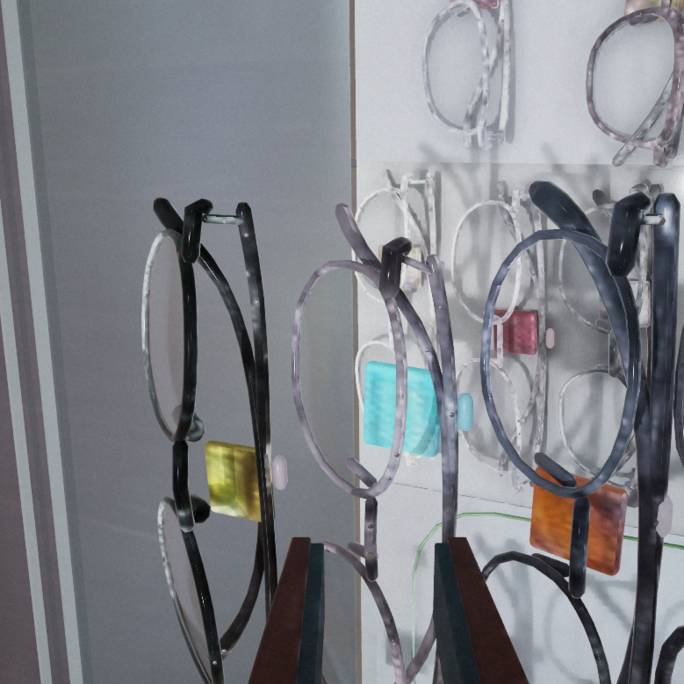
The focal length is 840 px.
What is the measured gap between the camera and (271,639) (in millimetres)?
152

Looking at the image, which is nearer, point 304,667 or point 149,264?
point 304,667

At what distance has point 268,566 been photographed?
229mm

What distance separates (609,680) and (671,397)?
0.060 metres

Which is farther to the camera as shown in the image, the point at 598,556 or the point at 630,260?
the point at 598,556

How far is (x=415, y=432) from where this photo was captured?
209 millimetres

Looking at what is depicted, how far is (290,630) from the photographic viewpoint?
15.5 cm

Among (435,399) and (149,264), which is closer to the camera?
(435,399)

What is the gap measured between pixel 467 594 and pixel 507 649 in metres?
0.019

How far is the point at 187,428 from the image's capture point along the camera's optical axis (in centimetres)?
20.7

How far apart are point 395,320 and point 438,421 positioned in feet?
0.122

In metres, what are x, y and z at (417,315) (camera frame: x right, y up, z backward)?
(0.018, 0.006, -0.200)

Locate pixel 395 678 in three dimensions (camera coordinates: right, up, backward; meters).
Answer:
(0.012, -0.078, -0.196)

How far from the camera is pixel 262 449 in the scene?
0.745 feet

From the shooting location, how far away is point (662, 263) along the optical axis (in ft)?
0.547

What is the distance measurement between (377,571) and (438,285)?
68 millimetres

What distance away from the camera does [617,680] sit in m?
0.199
